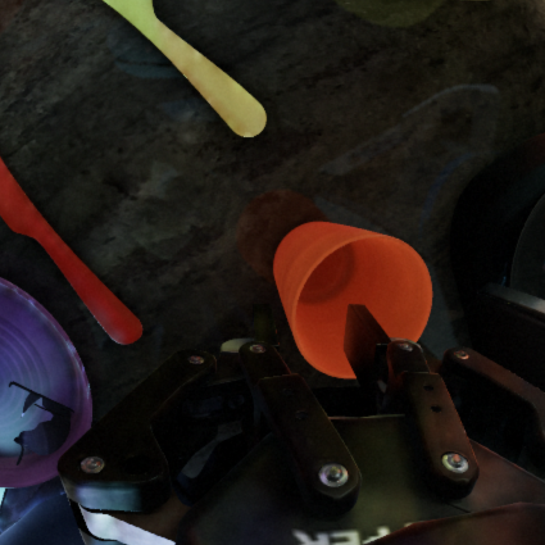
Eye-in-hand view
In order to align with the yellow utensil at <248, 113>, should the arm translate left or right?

I'm going with left.

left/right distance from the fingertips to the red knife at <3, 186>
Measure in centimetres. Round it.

Around 17 cm left.

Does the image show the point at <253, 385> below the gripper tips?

Yes.

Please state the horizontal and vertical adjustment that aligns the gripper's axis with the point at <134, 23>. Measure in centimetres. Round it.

Shift 9 cm left and 15 cm up.

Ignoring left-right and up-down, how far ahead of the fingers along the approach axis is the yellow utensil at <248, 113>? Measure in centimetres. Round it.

Close to 9 cm.

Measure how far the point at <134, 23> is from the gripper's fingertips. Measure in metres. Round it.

Approximately 0.19 m.

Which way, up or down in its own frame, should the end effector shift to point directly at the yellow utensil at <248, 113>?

Shift up.

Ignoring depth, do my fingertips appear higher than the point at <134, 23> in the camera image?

No.

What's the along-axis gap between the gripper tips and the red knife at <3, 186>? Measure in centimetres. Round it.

Roughly 8 cm.

